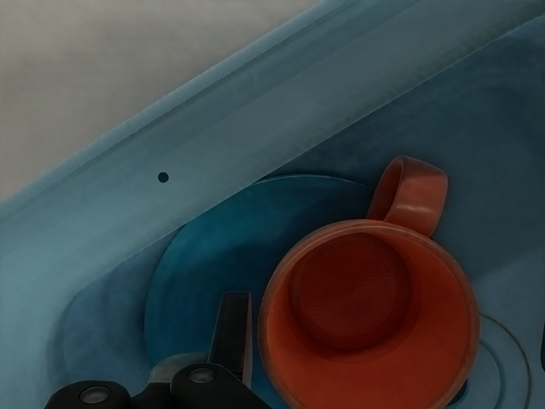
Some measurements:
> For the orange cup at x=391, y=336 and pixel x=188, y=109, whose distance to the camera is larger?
the orange cup at x=391, y=336
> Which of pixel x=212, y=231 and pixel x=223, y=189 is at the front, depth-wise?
pixel x=223, y=189
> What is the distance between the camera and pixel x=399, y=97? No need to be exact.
around 19 cm
